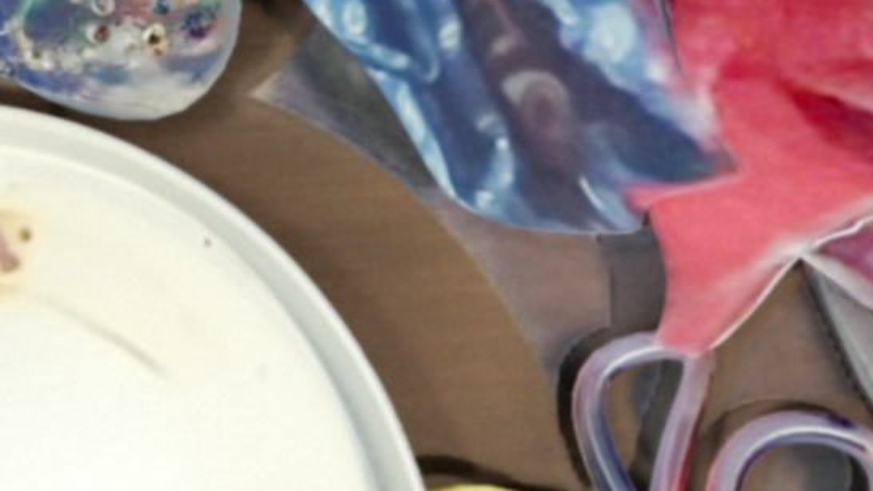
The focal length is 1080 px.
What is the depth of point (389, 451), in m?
0.267
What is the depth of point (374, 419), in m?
0.270
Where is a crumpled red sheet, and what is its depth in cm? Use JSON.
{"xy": [817, 104], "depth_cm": 26.8}
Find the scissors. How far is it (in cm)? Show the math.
Pixel: (665, 490)
Edge pixels: (572, 411), (695, 444)
Size in pixels = √((695 − 572)² + (444 − 411)²) = 127 px
Actual size ≈ 3.3 cm
Depth = focal length × actual size ÷ size in pixels = 1080 × 3.3 ÷ 127 = 28.1 cm
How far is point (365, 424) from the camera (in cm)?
27.5
